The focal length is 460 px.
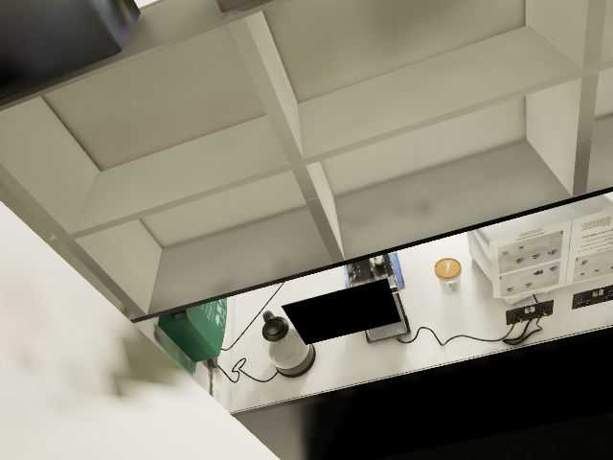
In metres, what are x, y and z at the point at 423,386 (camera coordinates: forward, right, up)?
(1.765, 0.447, -0.597)

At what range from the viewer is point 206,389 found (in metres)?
1.669

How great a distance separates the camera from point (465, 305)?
1.784m

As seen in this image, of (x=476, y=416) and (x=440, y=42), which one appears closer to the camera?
(x=440, y=42)

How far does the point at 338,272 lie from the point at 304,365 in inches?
18.88

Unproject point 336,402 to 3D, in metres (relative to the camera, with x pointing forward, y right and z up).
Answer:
(1.806, 0.118, -0.674)

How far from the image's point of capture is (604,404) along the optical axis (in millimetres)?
2011

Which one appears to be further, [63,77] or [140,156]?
[140,156]

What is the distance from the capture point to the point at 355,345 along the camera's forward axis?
181.9 centimetres

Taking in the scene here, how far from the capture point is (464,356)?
5.419 feet

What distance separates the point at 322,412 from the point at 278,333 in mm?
422

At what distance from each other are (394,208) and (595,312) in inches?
34.94

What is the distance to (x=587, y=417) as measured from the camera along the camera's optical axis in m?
2.192

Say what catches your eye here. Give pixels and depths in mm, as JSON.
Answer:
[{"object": "glass kettle", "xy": [295, 354], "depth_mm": 1723}, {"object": "notice", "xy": [540, 264], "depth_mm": 1305}, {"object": "wall socket", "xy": [584, 298], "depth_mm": 1431}]

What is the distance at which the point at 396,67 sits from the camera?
1.158 m

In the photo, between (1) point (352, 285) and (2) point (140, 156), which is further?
(1) point (352, 285)

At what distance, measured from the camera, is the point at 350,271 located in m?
1.764

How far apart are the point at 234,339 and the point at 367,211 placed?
3.325 ft
